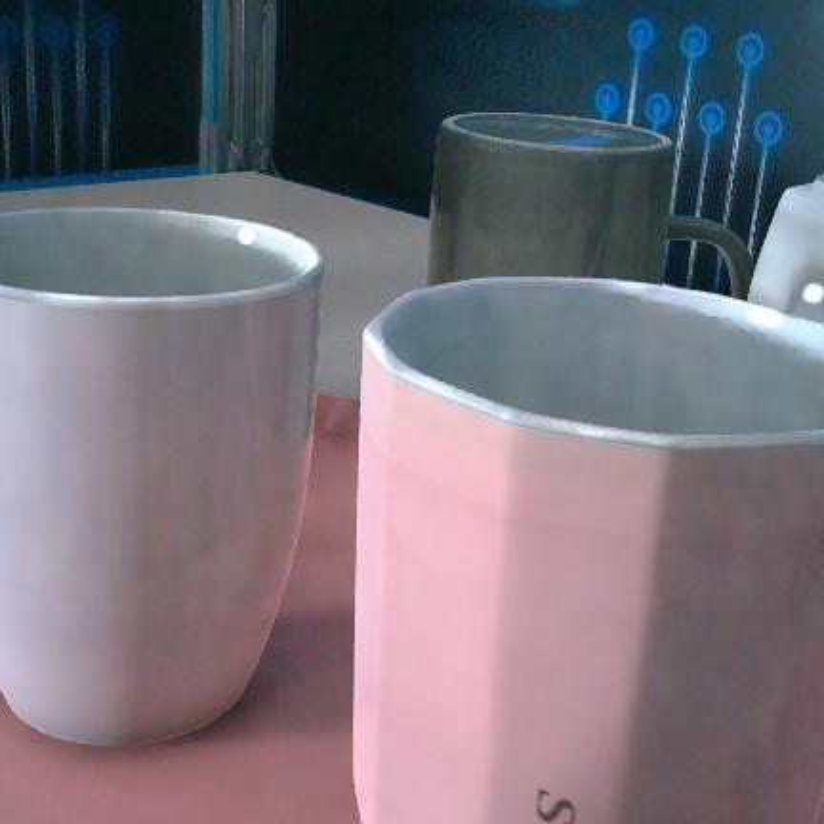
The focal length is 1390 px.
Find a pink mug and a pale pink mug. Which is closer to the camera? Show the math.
Pink mug: pixel (580, 618), depth: about 18.4 cm
Pale pink mug: pixel (90, 340), depth: about 25.1 cm
Depths: 18.4 < 25.1
Closer: pink mug
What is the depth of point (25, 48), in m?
0.892
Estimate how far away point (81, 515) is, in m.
0.263
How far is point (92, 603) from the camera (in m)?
0.272
